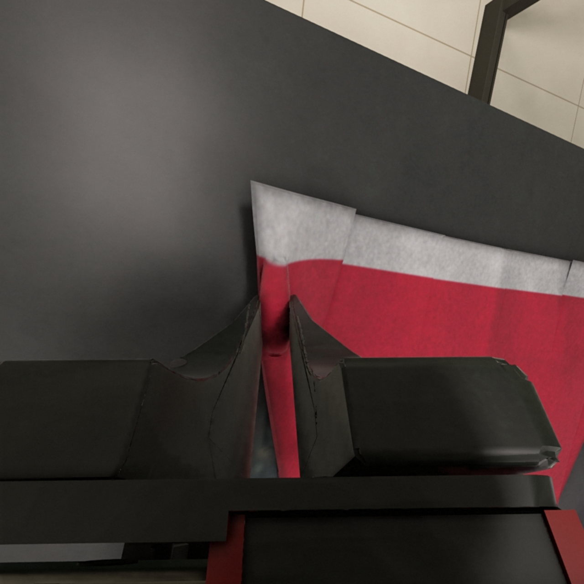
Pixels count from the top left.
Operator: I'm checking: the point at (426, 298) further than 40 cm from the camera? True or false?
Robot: False.
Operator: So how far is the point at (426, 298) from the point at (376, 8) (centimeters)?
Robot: 110.3 cm.
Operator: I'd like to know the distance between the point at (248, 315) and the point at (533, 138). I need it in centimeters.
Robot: 24.7 cm.
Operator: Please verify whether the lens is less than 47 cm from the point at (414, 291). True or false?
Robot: True.
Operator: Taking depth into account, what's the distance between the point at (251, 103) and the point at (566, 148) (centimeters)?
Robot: 24.1 cm.
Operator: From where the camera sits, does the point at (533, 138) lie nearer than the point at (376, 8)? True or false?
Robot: True.
